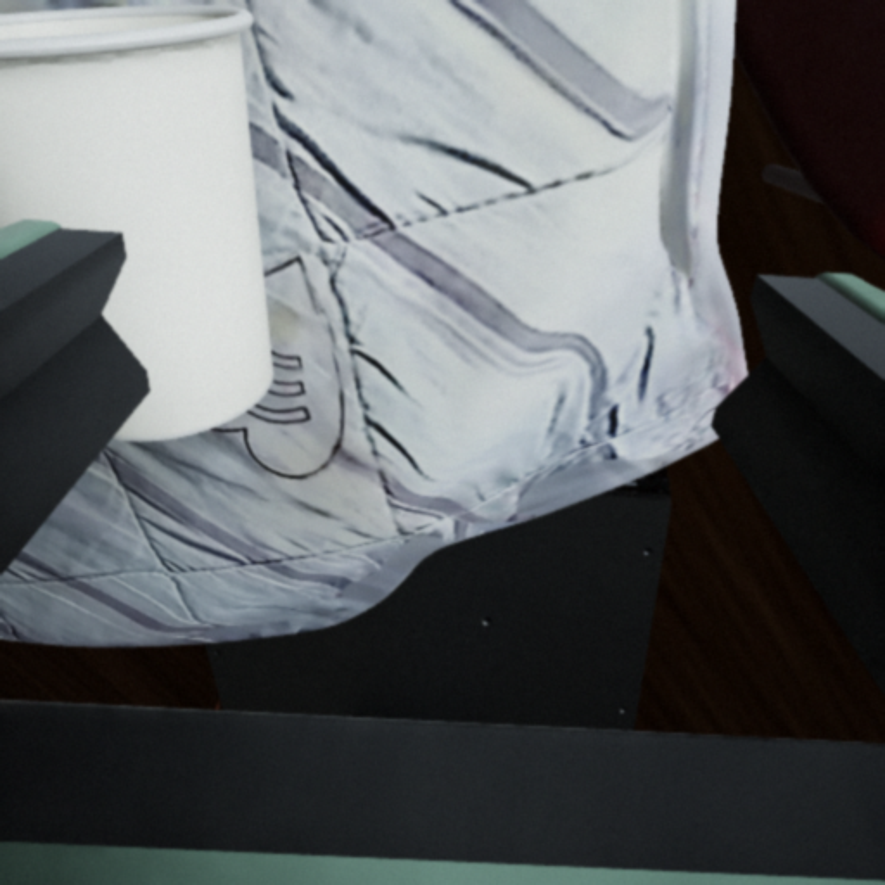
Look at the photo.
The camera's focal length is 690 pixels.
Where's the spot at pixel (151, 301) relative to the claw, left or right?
left
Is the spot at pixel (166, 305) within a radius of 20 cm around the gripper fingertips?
yes
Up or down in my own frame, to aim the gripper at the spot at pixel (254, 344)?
down
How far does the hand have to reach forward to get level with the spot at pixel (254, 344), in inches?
2.4 in
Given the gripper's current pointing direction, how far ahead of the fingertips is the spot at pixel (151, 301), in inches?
1.6 in
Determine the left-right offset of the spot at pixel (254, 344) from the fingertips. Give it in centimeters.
left 4.7 cm
